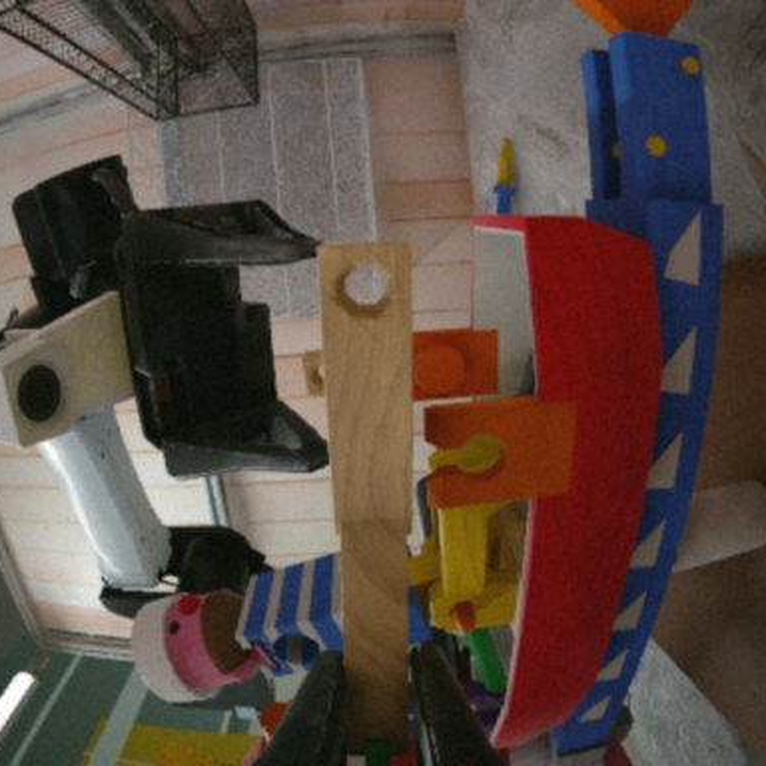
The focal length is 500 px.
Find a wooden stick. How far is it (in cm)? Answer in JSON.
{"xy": [372, 405], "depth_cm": 8.1}
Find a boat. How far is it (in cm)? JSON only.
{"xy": [567, 513], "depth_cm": 10.3}
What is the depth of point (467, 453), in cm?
14.3
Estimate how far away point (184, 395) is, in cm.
24.0
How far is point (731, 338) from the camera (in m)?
0.16
